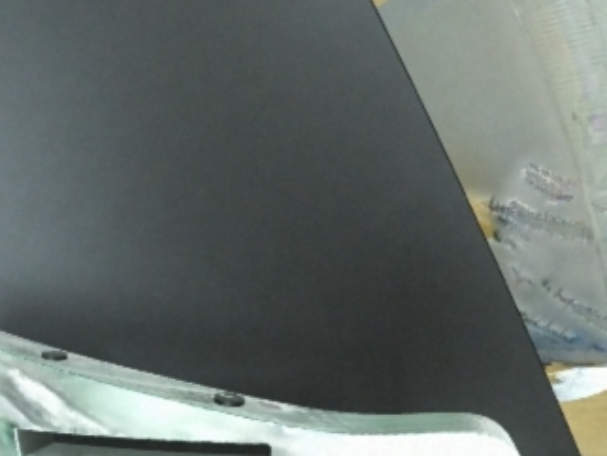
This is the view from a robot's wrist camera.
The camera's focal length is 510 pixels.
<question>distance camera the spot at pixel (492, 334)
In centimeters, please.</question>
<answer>31.7</answer>
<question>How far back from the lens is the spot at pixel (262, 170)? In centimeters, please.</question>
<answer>27.0</answer>
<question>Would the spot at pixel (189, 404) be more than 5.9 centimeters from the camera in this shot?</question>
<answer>yes</answer>
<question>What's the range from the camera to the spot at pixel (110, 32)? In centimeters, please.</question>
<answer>24.4</answer>
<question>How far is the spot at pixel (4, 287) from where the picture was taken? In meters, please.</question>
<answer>0.220</answer>
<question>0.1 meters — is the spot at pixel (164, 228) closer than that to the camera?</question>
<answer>no</answer>
